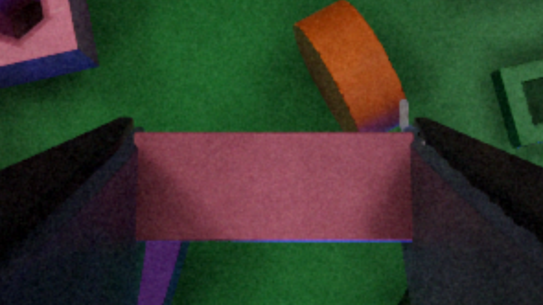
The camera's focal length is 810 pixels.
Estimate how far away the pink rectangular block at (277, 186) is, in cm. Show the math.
Physical size ≈ 2.9 cm
Endpoints: (138, 186), (410, 186)
Size in pixels = 410 - 138 = 272 px
Depth = focal length × physical size / size in pixels = 810 × 2.9 / 272 = 8.6 cm
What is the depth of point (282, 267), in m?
0.199
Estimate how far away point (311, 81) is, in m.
0.207
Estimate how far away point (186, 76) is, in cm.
20.7
